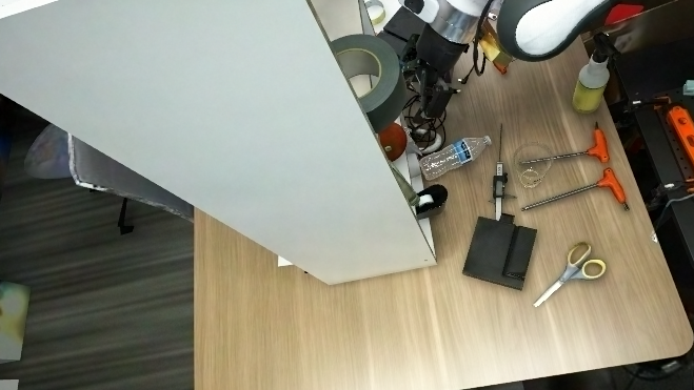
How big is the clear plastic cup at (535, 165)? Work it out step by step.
Actual size ≈ 10.5 cm
Edges: (527, 142), (541, 181)
Size in the image = √((541 − 527)² + (181 − 142)²) = 41 px
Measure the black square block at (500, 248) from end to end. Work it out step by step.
Actual size ≈ 18.5 cm
Edges: (491, 282), (510, 214)
Size in the image = √((510 − 491)² + (282 − 214)²) = 71 px
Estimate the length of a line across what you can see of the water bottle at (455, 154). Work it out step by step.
Actual size ≈ 18.9 cm
Edges: (422, 171), (486, 140)
Size in the image = √((486 − 422)² + (171 − 140)²) = 71 px
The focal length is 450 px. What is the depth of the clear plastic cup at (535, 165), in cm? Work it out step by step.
Distance = focal length × actual size / size in the image = 450 × 10.5 / 41 = 115.2 cm
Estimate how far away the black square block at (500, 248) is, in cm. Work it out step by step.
Distance = focal length × actual size / size in the image = 450 × 18.5 / 71 = 117.3 cm
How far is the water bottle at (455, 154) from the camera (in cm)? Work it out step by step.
Distance = focal length × actual size / size in the image = 450 × 18.9 / 71 = 119.8 cm
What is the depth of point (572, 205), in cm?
112.1
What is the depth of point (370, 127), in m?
0.531
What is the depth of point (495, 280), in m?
1.077
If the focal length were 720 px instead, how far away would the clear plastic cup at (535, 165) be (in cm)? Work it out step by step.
Distance = focal length × actual size / size in the image = 720 × 10.5 / 41 = 184.4 cm
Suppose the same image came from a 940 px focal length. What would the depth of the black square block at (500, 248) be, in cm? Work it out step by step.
Distance = focal length × actual size / size in the image = 940 × 18.5 / 71 = 244.9 cm
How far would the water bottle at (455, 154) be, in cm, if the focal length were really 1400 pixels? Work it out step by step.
Distance = focal length × actual size / size in the image = 1400 × 18.9 / 71 = 372.7 cm
